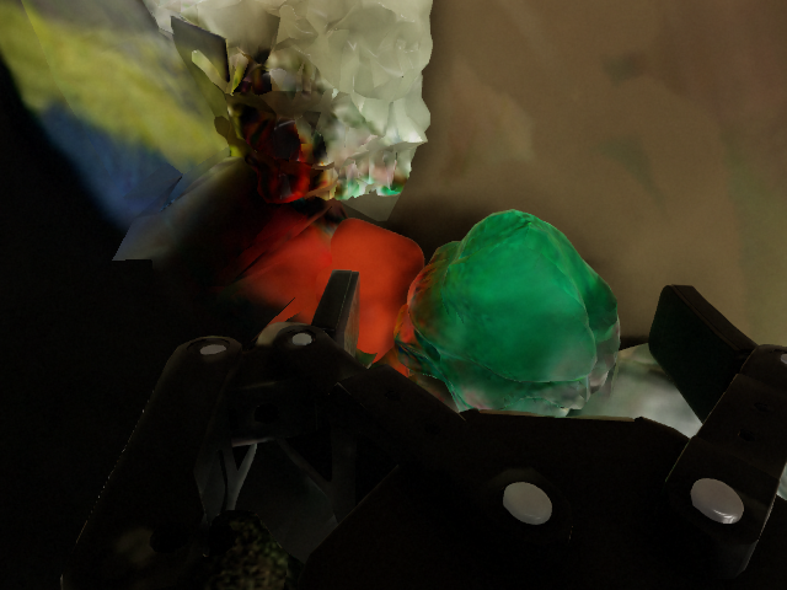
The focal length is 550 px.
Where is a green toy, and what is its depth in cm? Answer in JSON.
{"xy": [557, 321], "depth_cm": 14.9}
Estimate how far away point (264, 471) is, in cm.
16.3
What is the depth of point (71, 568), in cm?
6.6
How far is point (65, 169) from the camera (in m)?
0.14
